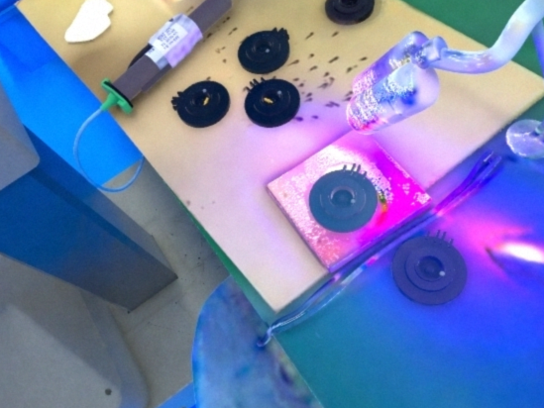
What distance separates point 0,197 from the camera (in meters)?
0.480

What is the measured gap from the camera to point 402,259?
0.333m

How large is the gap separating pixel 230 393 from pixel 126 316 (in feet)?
1.855

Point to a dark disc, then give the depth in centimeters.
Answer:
[340, 207], 33.7 centimeters

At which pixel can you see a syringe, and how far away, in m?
(119, 92), 0.430 m

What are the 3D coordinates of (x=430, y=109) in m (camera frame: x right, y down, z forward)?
(0.142, -0.085, 0.391)

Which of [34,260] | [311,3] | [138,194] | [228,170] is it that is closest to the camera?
[228,170]

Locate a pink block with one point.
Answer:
(352, 147)

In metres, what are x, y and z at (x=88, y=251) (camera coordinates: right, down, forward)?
(-0.274, 0.070, 0.643)

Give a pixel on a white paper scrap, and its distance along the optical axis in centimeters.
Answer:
[97, 13], 51.1 centimeters

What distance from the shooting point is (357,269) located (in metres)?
0.338

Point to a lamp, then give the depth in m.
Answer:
(382, 99), 0.254 m

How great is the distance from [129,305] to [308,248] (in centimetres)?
60.2

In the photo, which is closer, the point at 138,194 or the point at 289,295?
the point at 289,295

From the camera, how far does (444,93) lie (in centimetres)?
39.5

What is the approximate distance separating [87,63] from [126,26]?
0.064m

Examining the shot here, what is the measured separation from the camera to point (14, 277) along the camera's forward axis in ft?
2.304

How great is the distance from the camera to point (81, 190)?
612 mm

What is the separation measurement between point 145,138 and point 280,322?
0.747 feet

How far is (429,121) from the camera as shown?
0.385 metres

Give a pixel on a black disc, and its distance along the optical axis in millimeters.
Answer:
(342, 12), 448 millimeters

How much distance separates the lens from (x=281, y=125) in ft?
1.340
